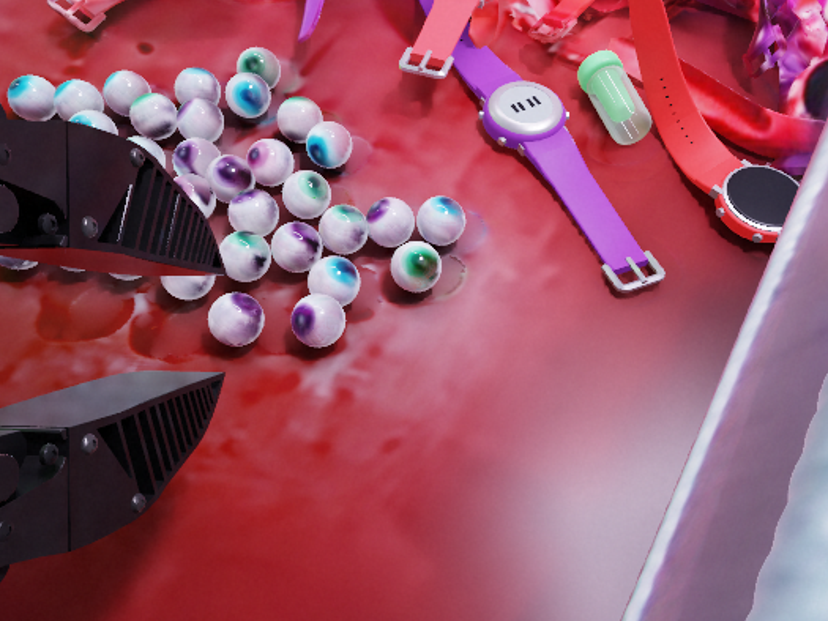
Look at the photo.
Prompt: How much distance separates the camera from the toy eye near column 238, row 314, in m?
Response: 0.229 metres.

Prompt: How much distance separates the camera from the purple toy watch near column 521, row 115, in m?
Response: 0.290 metres.

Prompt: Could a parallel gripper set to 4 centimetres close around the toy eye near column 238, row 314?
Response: Yes.

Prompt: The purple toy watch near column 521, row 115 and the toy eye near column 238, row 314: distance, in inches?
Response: 5.7 inches.

